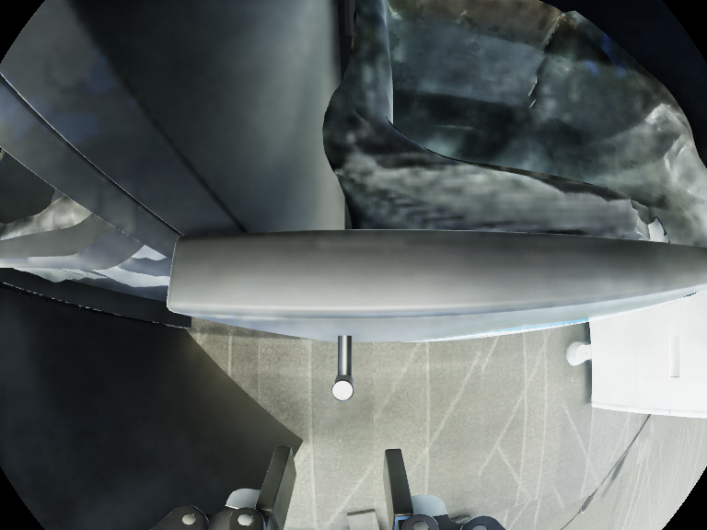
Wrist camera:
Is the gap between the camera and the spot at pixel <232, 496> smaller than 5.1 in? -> Yes
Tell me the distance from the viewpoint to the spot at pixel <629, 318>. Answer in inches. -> 19.3 in
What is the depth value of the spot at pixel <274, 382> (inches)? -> 26.8 in
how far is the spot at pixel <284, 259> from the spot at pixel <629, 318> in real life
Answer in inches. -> 35.1 in
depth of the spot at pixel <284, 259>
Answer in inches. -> 2.4 in
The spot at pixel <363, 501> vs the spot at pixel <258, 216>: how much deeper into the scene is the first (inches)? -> 19.7 in
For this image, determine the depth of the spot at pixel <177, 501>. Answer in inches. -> 7.6 in
